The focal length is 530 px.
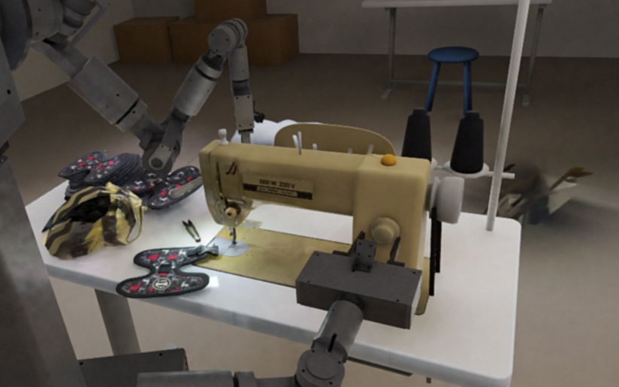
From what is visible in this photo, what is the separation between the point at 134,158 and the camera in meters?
1.429

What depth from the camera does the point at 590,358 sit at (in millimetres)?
1821

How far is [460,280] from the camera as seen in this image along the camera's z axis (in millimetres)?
1028

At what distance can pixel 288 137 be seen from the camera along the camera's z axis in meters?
1.744

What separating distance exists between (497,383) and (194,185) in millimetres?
666

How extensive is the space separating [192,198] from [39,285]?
1.752ft

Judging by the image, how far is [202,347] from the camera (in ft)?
6.116

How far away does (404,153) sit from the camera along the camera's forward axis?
3.746ft

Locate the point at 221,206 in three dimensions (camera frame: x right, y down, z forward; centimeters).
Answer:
(-17.9, 2.6, 105.5)

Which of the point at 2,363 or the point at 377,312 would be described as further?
the point at 2,363

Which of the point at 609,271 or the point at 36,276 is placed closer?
the point at 36,276

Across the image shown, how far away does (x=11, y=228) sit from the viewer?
30.91 inches

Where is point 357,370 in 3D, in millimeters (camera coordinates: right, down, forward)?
(154, 587, 1772)

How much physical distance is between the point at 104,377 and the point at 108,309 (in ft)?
0.879

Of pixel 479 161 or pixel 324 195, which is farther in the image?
pixel 479 161

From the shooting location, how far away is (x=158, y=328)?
1.956 metres

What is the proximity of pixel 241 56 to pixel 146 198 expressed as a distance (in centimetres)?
44.6
